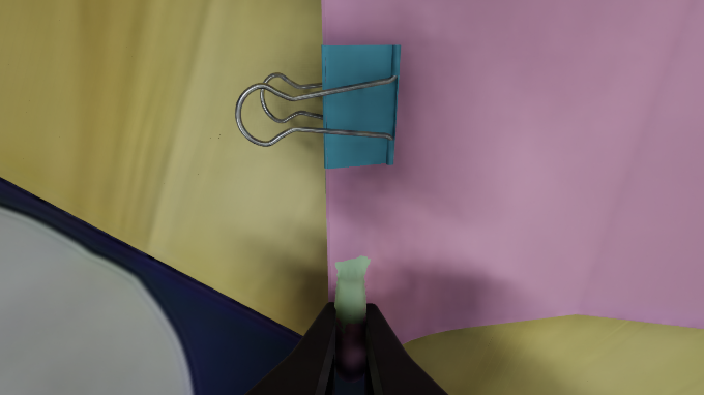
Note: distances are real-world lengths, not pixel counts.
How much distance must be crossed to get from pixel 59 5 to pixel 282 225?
0.124m

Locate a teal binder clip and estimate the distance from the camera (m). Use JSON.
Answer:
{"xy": [351, 85], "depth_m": 0.094}

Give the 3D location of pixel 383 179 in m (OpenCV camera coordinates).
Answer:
(0.009, -0.005, 0.109)

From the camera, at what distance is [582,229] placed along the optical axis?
0.132m

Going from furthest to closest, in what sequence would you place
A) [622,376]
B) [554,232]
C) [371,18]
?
[622,376] > [554,232] > [371,18]

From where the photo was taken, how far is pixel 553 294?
14.2 centimetres

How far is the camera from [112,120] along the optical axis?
0.158 m

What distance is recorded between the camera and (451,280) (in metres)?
0.130

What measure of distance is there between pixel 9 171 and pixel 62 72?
0.237 feet

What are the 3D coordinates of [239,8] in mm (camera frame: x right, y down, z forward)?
(-40, -68, 129)

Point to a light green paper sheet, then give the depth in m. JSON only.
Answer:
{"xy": [353, 276], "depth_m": 0.105}

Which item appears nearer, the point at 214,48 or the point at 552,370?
the point at 214,48

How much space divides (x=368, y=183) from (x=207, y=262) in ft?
0.380

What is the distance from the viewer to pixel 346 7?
0.295 ft

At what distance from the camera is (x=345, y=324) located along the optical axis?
9.9 centimetres

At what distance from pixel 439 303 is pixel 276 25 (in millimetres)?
117

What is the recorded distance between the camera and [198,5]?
131mm

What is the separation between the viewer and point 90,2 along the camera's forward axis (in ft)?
0.451
